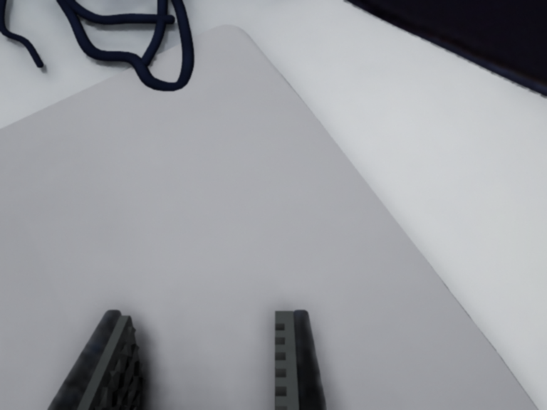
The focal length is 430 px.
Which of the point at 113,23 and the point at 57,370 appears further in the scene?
the point at 113,23

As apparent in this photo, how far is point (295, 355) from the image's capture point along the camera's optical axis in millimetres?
83

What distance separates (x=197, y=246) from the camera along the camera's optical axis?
4.58 inches

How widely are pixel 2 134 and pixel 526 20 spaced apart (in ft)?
0.570

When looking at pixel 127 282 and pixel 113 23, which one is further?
pixel 113 23

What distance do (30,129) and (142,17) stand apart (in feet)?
0.169

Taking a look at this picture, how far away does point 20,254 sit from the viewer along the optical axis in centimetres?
11.5

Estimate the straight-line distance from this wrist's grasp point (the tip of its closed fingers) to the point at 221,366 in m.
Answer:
0.008

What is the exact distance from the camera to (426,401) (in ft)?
0.339

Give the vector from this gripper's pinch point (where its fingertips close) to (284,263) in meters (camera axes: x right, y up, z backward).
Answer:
(0.018, 0.018, -0.015)

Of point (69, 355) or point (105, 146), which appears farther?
point (105, 146)

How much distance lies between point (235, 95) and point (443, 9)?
80 millimetres

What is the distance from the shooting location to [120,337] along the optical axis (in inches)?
3.51

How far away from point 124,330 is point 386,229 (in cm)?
7.1

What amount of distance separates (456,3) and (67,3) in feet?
0.437

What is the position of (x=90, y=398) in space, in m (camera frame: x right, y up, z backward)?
(-0.032, -0.034, -0.075)

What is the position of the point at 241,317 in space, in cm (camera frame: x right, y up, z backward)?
(-0.8, -2.9, -11.0)

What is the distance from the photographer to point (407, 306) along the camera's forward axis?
111 millimetres

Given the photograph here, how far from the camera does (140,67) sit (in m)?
0.136

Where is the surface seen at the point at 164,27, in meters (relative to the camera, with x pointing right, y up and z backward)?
(-0.036, 0.059, -0.143)

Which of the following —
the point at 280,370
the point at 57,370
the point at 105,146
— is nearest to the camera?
the point at 280,370

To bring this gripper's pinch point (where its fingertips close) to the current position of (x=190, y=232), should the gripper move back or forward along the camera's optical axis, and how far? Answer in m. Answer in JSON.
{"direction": "forward", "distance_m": 0.018}

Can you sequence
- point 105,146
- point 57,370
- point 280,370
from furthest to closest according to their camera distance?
point 105,146 → point 57,370 → point 280,370

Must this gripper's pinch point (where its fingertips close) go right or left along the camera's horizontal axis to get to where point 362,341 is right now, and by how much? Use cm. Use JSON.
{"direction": "right", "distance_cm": 3.7}

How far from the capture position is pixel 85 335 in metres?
0.108

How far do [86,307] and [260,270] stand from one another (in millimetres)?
46

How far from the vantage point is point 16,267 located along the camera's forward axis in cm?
11.4
